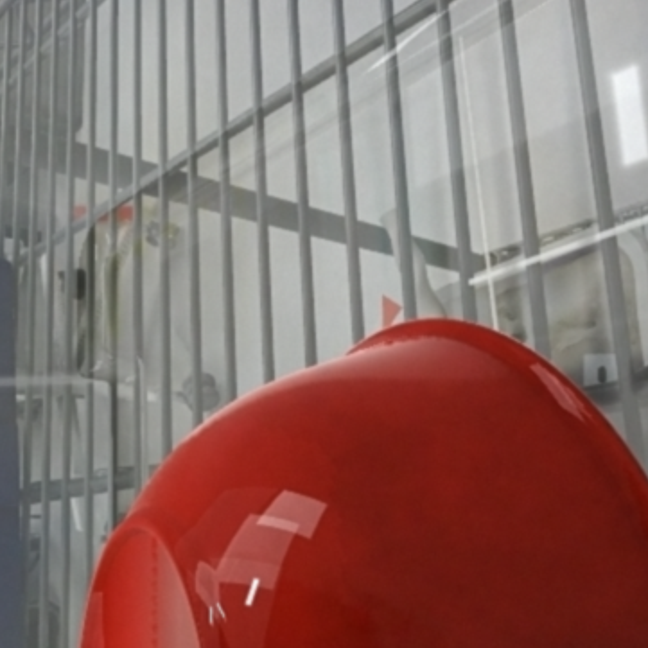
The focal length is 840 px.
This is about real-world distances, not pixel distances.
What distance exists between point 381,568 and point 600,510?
34 millimetres

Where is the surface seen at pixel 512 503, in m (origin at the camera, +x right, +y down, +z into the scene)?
(0.028, 0.027, 0.120)

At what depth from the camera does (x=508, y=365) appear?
0.15 metres

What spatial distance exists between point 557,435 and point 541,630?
33mm

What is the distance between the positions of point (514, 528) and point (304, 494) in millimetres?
31

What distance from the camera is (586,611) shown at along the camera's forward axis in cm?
11.1

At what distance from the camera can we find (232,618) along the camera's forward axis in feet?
0.39

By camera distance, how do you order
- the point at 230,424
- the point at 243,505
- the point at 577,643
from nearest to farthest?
the point at 577,643
the point at 243,505
the point at 230,424

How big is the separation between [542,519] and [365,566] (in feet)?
0.09

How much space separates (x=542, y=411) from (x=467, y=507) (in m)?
0.03

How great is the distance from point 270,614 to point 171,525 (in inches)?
1.17

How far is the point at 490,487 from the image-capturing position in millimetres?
122

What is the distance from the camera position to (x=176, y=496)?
0.475 ft

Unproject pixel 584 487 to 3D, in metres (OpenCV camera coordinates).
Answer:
(0.039, 0.025, 0.123)

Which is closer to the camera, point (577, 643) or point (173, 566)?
point (577, 643)

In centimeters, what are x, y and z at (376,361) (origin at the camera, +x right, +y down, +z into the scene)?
(1.0, 0.8, 15.7)

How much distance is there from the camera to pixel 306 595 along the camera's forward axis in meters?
0.12

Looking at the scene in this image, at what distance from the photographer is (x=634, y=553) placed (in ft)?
0.38

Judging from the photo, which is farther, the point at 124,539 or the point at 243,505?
the point at 124,539

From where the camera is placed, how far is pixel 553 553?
11.5cm

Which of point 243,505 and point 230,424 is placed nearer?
point 243,505

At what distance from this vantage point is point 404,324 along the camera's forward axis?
0.18m

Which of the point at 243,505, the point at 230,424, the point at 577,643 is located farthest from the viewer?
the point at 230,424
